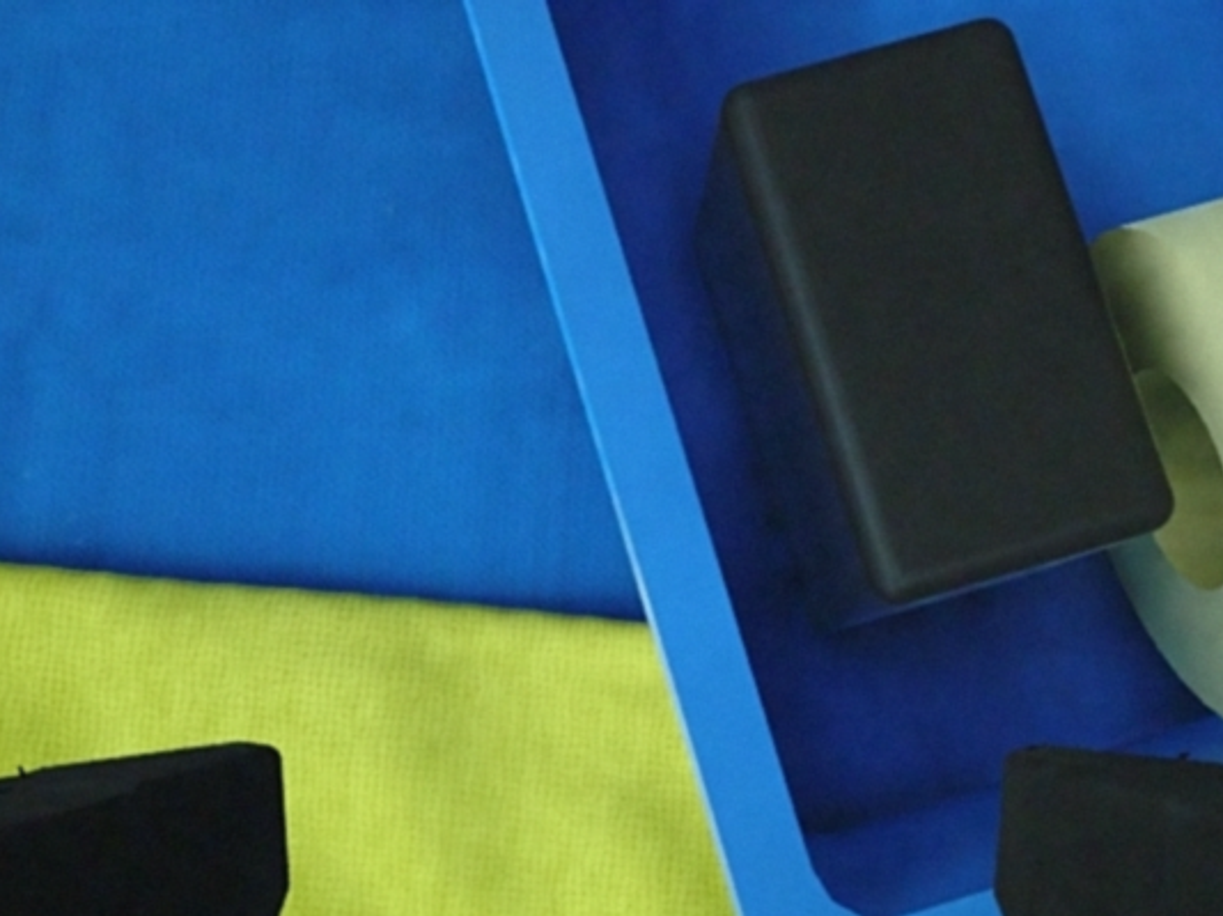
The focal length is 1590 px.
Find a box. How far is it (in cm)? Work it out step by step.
Location: (912, 435)
Opposite edges: (836, 57), (998, 582)
Size in the image = √((998 − 836)² + (582 − 57)²) = 549 px
Actual size ≈ 6.9 cm
Distance = focal length × actual size ÷ size in the image = 1590 × 6.9 ÷ 549 = 20.0 cm
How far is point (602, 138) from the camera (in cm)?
26.6
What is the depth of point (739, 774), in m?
0.182
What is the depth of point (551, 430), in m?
0.327
